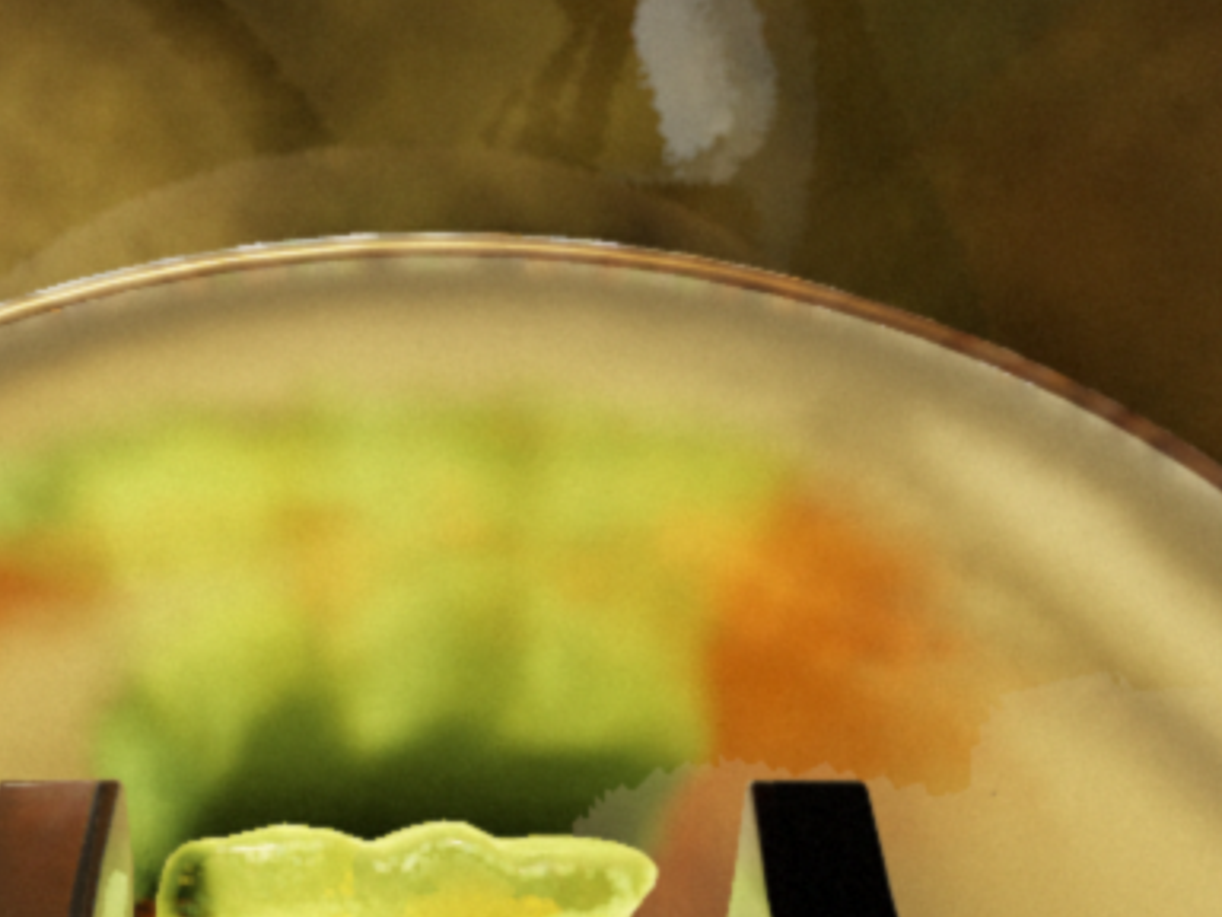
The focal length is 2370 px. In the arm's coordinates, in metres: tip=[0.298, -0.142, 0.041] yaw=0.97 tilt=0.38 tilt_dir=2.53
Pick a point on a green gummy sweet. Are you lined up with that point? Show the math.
Green gummy sweet: at (214, 889)
Spot straight below the gripper: (413, 781)
Offset right in the image: about -0.013 m
Offset up in the image: about -0.004 m
Image right, in the arm's axes = (cos(yaw), sin(yaw)) = (cos(0.97), sin(0.97)) = (0.565, 0.825)
Image up, in the arm's axes = (-sin(yaw), cos(yaw)) = (-0.825, 0.565)
Move = offset right * image right + offset up * image up = -0.013 * (0.565, 0.825) + (-0.004) * (-0.825, 0.565) = (-0.004, -0.013) m
Goal = tip + move = (0.298, -0.142) + (-0.004, -0.013) = (0.294, -0.155) m
Length of the move = sqrt((-0.004)^2 + (-0.013)^2) = 0.014 m
Lined up (within 0.02 m)? 0.014 < 0.02, so yes
